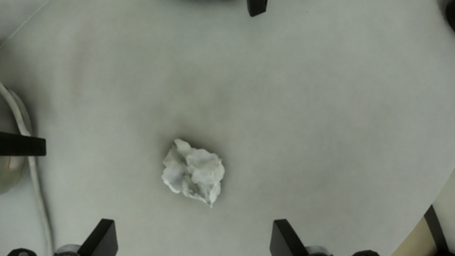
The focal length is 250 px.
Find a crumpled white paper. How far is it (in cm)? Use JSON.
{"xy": [204, 171], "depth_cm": 21.2}
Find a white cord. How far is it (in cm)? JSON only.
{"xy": [18, 117], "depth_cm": 24.6}
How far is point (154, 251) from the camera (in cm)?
25.7
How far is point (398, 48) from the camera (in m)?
0.281
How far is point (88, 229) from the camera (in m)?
0.265
